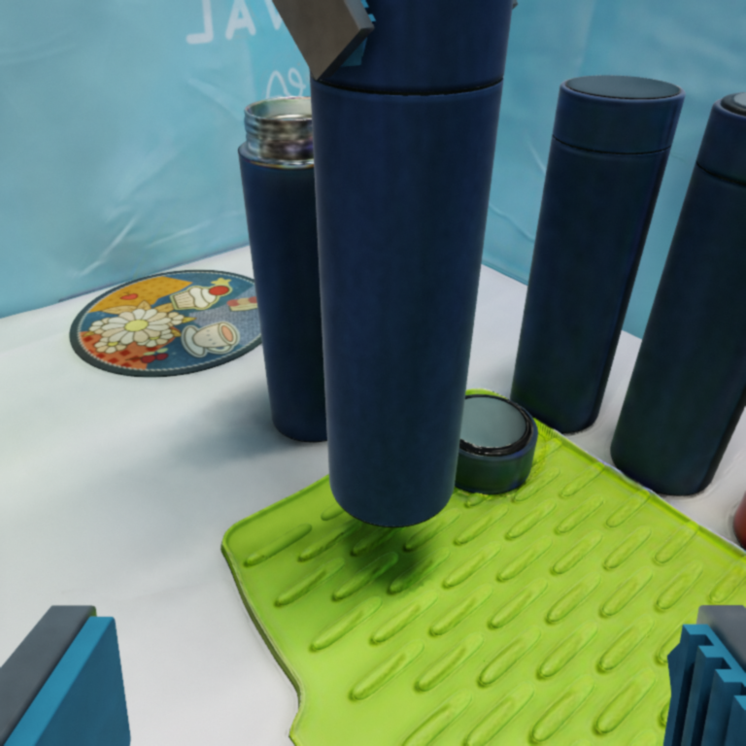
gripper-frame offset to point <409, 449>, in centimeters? 1.2 centimeters to the right / 3.9 centimeters down / 17.3 centimeters forward
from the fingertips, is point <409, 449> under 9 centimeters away no
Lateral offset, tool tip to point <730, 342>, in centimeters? 17.9 centimeters to the right
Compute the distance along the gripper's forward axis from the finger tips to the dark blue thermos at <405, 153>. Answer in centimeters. 13.0 centimeters
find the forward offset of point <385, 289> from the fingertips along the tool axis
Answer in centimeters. 14.7 centimeters
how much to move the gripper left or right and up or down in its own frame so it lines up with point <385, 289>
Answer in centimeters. 0.1 centimeters to the right / 3.2 centimeters up
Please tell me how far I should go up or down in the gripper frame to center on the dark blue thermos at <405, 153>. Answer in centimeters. 7.5 centimeters up
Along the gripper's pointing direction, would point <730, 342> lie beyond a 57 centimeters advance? no
